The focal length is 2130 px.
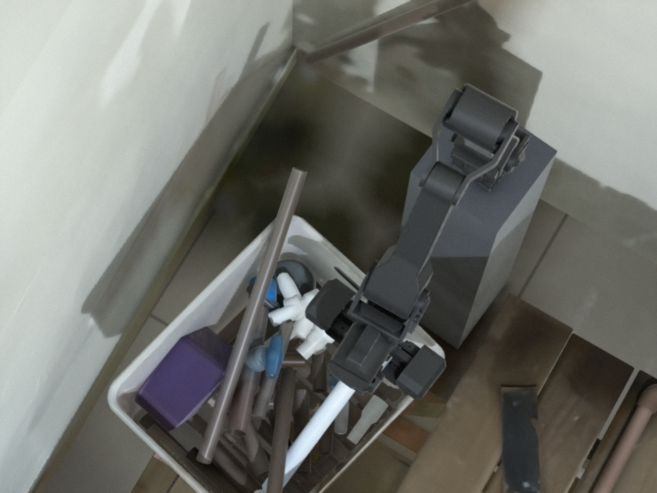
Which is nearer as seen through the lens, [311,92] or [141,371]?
[141,371]

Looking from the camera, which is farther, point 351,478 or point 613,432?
point 351,478

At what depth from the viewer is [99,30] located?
2389 millimetres

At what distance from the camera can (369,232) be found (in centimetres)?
352.2

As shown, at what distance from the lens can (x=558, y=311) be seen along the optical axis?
3.491m

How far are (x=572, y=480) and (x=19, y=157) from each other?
0.846m

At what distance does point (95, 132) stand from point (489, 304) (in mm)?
1066

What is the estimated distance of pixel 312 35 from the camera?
11.284 feet

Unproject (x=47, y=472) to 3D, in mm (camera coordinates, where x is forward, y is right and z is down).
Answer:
(3345, -440, 355)

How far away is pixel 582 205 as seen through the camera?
3.457m

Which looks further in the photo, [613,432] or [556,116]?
[556,116]

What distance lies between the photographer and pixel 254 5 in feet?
10.165

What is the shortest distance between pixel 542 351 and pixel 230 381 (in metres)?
0.420

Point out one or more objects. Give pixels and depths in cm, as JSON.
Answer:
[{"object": "white tube", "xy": [296, 458], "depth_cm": 283.5}, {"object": "purple box", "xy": [194, 368], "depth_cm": 286.1}, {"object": "dark flat strip", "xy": [527, 473], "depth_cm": 271.0}, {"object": "long brown pipe", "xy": [242, 345], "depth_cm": 284.1}]

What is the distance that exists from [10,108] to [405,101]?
134.5cm

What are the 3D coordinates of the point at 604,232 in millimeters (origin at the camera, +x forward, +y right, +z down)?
(3516, 456, -23)

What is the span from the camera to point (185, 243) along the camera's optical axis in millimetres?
3469

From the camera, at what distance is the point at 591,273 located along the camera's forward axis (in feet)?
11.514
